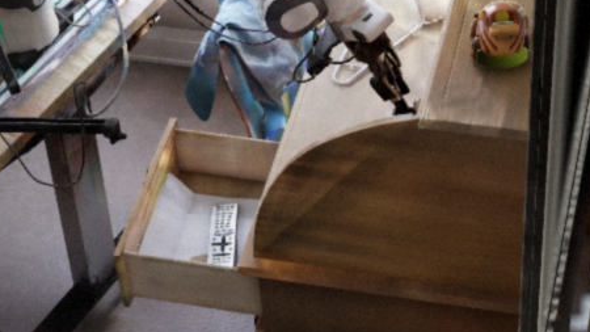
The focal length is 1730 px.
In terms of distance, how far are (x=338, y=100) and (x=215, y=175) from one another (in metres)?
0.296

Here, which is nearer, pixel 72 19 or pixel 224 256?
pixel 224 256

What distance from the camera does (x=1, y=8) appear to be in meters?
3.337

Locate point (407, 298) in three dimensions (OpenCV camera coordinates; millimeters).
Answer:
(194, 229, 2984)

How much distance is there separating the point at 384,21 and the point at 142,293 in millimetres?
674

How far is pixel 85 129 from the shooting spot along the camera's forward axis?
2.942 meters

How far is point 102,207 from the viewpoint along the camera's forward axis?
148.25 inches

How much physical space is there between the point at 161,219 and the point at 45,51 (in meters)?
0.442

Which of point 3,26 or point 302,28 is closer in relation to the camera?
point 302,28

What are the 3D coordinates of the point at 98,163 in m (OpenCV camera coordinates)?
(-0.419, -0.006, 3.682)

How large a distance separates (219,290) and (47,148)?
63.1 cm

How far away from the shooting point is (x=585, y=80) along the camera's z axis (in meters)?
2.292

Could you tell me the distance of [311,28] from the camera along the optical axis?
119.40 inches

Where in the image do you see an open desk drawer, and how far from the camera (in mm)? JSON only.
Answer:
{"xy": [190, 162], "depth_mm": 3382}

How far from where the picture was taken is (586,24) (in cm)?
215.6

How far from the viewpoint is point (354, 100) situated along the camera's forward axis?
129.39 inches

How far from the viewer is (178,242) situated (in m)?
3.262

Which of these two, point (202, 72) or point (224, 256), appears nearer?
point (224, 256)

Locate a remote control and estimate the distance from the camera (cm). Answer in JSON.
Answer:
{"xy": [227, 248], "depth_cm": 321.2}
